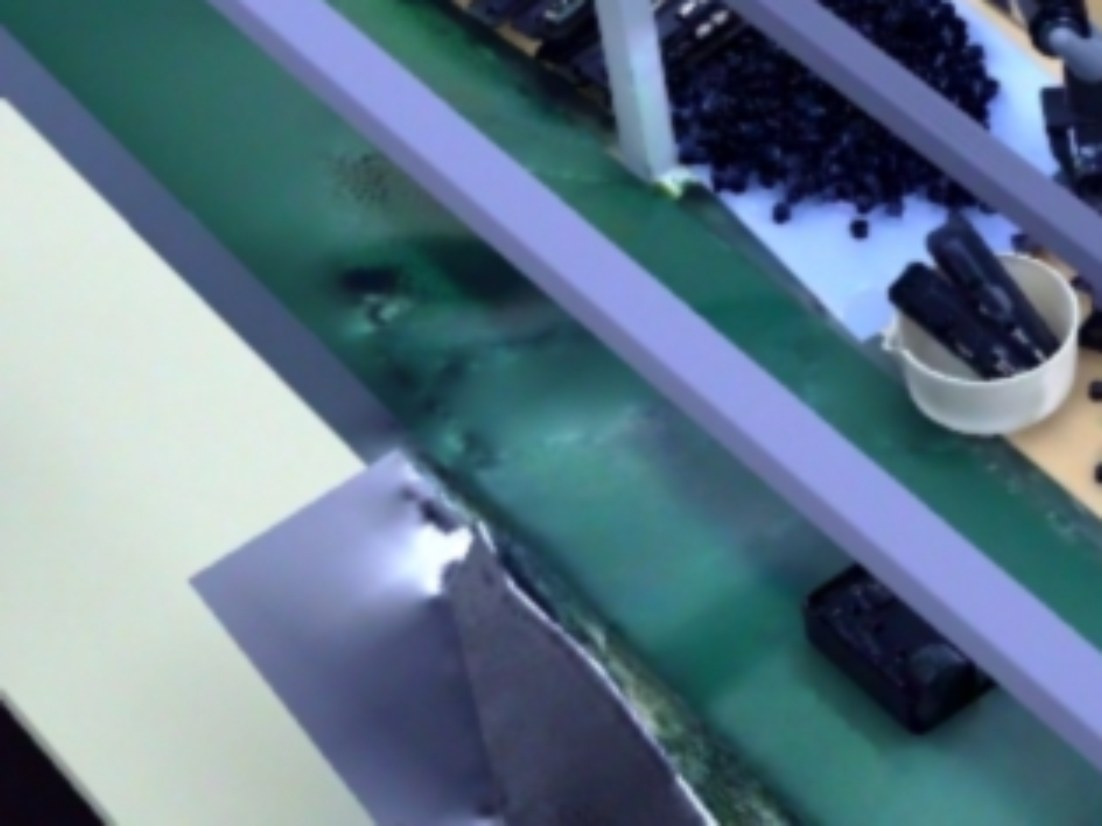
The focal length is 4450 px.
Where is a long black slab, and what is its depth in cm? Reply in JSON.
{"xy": [949, 246], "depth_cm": 429.6}
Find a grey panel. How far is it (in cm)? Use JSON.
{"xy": [512, 645], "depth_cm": 411.2}
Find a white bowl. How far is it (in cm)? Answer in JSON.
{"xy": [977, 411], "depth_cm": 422.7}
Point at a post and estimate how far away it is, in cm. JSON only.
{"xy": [641, 120], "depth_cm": 448.5}
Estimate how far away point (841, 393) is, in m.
4.320
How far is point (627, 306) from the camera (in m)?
3.138
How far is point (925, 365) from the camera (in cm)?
433.2
